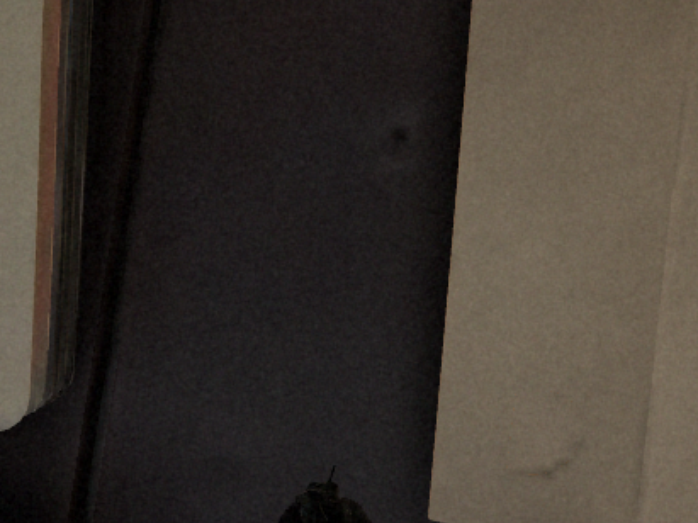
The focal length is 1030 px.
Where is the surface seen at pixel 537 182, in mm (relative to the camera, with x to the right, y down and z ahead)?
(30, -13, 164)

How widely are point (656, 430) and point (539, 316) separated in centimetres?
3.1

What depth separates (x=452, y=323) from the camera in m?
0.163

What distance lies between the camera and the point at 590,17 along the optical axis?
0.164 meters

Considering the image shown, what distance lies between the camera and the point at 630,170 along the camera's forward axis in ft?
0.558

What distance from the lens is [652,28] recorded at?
0.168 m

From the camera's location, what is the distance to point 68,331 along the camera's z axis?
16.5 cm

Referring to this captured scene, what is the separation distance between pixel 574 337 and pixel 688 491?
0.035m

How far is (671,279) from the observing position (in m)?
0.175

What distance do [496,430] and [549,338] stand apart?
0.017 m

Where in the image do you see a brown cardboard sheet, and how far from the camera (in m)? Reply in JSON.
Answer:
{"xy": [600, 187], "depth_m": 0.168}

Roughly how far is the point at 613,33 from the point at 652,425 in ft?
0.216

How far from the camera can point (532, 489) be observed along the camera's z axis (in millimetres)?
172

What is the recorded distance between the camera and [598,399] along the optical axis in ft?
0.571

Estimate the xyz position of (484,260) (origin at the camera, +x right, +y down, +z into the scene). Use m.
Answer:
(0.021, 0.000, 0.163)
